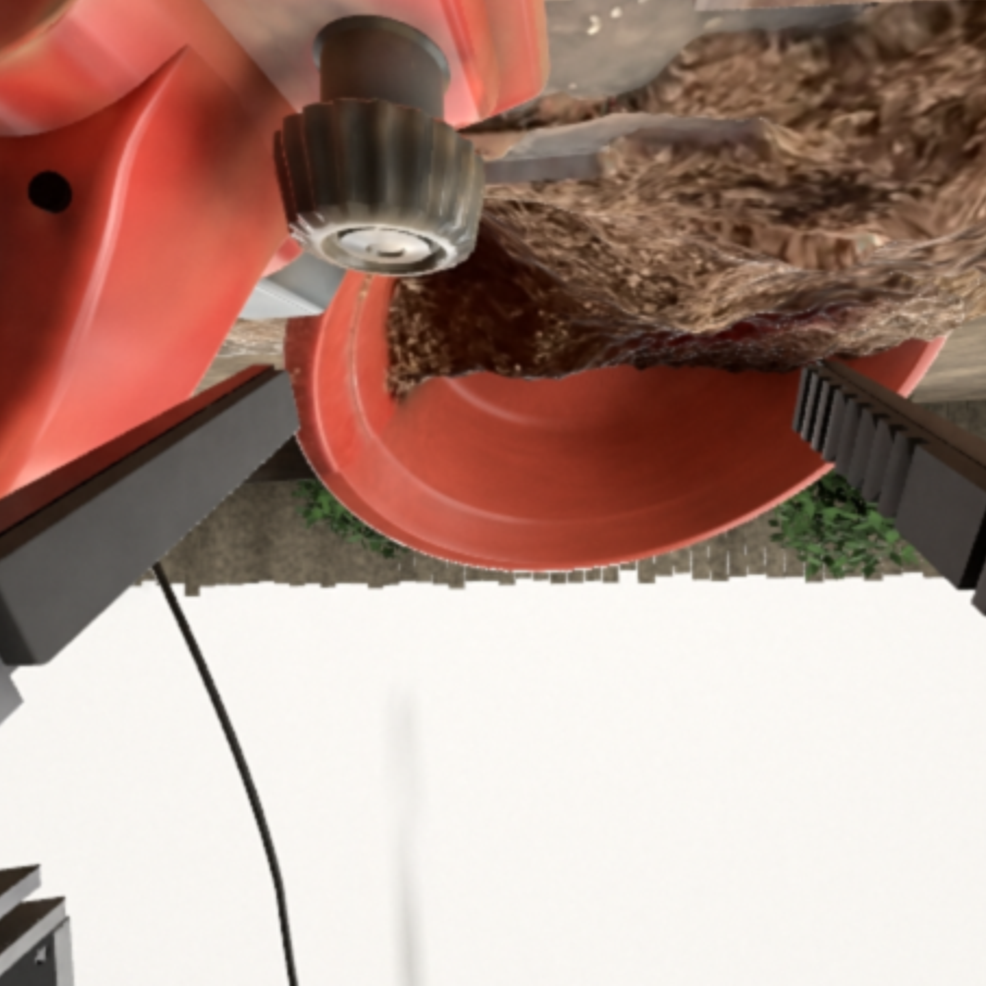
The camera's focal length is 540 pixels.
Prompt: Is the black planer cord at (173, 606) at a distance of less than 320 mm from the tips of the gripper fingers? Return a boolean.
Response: False

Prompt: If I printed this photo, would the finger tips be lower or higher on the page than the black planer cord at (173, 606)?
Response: Higher.

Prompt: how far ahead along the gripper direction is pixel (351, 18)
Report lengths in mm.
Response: About 40 mm.

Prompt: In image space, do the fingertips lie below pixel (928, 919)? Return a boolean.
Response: False.

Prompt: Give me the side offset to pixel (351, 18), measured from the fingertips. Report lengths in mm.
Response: 39 mm left.

